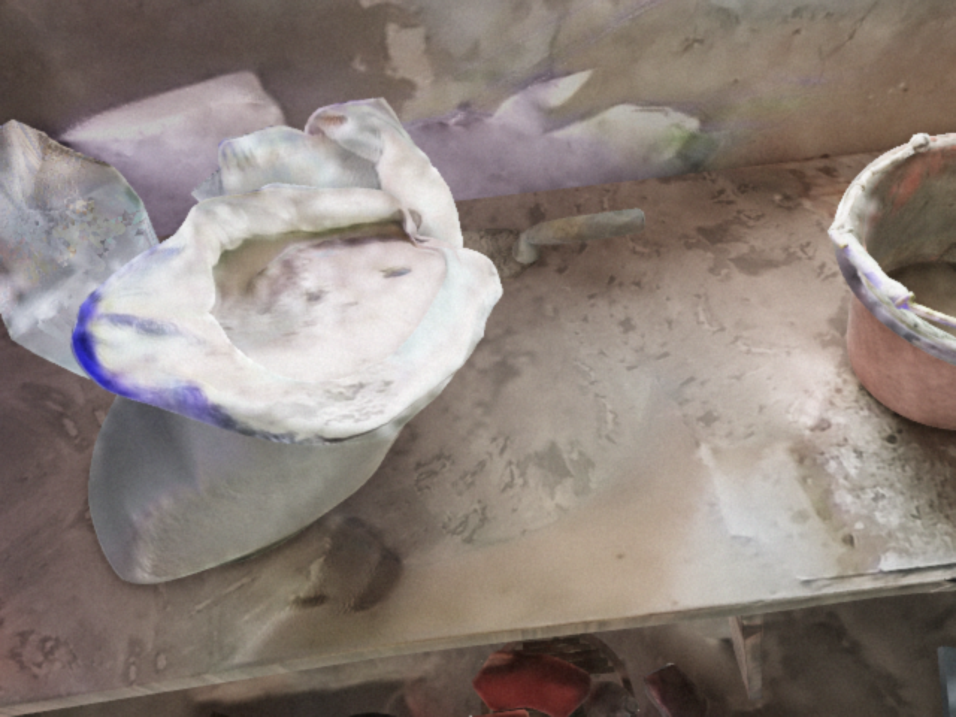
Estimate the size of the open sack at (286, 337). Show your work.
True span ≈ 43.7 cm
Opposite edges: (88, 504), (416, 229)
Span in the image = √((416 − 88)² + (504 − 229)²) = 428 px
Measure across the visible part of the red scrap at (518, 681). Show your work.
True span ≈ 20.1 cm
Opposite edges: (473, 677), (591, 689)
Span in the image = √((591 − 473)² + (689 − 677)²) = 119 px
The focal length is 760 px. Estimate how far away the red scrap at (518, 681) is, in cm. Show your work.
Depth = focal length × true span ÷ span in the image = 760 × 20.1 ÷ 119 = 128.4 cm
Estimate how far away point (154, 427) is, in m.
0.683
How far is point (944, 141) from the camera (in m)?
0.743
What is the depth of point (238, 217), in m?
0.698
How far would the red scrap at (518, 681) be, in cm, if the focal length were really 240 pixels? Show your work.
Depth = focal length × true span ÷ span in the image = 240 × 20.1 ÷ 119 = 40.5 cm
